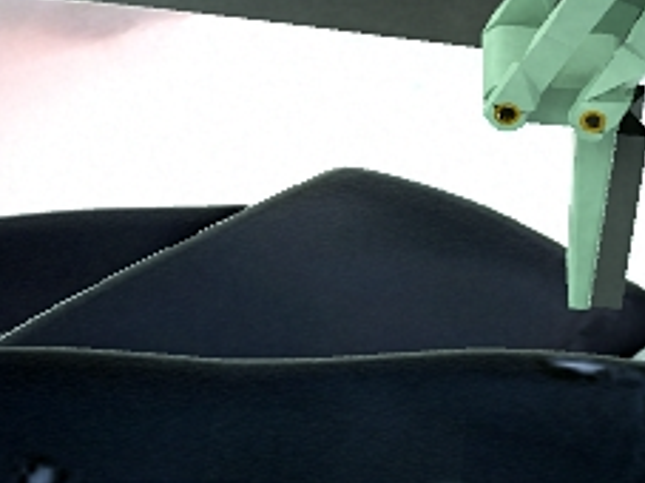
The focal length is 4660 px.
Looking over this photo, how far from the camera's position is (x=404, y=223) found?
124.8cm

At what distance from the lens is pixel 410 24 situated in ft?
6.47

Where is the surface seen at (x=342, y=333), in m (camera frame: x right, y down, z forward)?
(0.005, 0.024, 1.206)

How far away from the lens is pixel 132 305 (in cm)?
122.2

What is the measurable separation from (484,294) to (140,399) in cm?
10.1

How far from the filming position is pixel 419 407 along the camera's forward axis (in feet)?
3.83

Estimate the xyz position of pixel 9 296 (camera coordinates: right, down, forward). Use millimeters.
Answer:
(-84, 15, 1258)

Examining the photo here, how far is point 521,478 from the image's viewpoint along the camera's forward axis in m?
1.14

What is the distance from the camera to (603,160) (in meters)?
1.06

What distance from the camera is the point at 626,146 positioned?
1061 mm

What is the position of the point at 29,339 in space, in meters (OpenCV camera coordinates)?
(-0.076, 0.025, 1.210)

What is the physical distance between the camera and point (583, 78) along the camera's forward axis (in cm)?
105.5

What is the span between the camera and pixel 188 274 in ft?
4.04

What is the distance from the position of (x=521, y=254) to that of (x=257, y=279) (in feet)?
0.23
